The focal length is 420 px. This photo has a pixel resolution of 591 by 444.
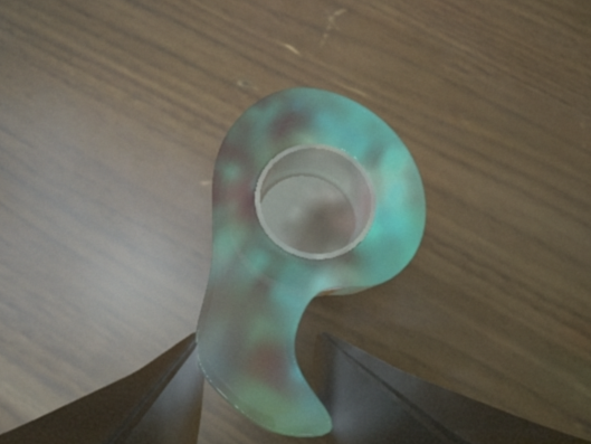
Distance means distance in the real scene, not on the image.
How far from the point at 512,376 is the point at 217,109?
14.5 centimetres

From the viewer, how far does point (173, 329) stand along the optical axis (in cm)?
14.7

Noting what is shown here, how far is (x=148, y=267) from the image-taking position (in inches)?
5.88

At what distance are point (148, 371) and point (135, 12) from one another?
15.6 cm

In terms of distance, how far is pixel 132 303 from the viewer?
147 millimetres

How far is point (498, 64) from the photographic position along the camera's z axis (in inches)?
7.10

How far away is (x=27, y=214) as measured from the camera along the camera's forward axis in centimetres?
14.7

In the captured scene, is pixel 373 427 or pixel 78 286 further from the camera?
pixel 78 286

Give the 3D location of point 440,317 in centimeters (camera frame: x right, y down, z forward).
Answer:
(5.2, 3.4, 16.0)

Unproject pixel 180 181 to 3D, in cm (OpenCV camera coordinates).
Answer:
(-4.4, -1.5, 15.6)

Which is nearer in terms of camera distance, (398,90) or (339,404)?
(339,404)

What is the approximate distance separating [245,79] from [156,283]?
0.087 m

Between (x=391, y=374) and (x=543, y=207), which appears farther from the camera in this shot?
(x=543, y=207)

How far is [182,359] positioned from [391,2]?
0.168 meters

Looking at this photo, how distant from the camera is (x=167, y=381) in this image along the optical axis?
61mm

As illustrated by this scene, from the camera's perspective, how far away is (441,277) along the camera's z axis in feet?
0.533

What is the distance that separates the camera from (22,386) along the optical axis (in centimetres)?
13.7

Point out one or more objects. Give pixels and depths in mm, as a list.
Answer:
- green tape dispenser (282, 187): 121 mm
